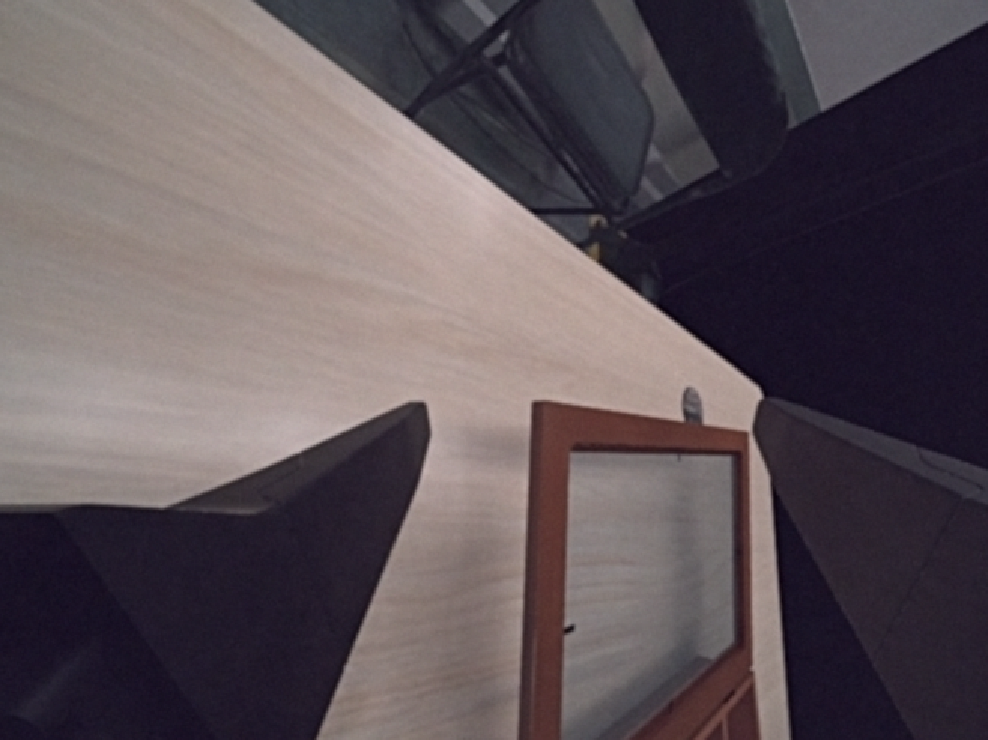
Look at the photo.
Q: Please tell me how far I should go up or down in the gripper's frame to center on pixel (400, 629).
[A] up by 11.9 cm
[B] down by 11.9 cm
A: [B]
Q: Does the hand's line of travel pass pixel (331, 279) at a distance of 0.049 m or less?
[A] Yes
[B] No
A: [B]
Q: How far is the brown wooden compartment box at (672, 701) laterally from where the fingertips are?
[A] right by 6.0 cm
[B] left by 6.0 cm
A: [A]
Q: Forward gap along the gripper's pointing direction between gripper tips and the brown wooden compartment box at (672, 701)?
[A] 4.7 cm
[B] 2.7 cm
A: [A]
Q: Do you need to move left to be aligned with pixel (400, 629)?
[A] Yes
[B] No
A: [A]
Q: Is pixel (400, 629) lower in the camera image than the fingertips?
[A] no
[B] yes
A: [B]
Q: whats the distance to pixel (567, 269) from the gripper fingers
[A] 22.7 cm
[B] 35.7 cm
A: [A]
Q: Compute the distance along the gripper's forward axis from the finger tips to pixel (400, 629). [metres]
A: 0.024 m.
